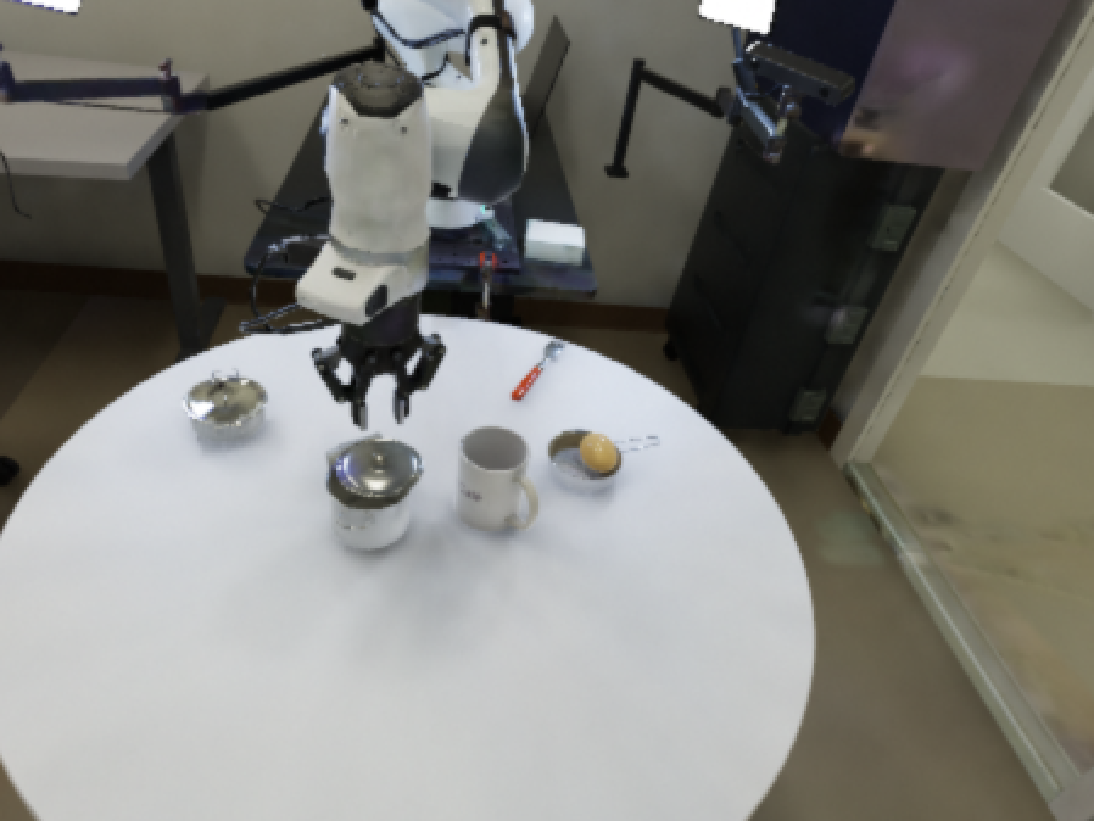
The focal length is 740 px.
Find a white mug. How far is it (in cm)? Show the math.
Pixel: (490, 449)
Edge pixels: (495, 426), (495, 531)
Span in the image = 531 - 426 = 105 px
Actual span ≈ 12.3 cm
Depth = focal length * actual span / span in the image = 740 * 12.3 / 105 = 86.7 cm
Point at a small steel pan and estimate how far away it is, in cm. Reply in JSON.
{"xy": [561, 456], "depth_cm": 99.7}
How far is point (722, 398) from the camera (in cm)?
214.9
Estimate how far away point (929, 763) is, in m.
1.53
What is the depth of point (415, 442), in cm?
98.2
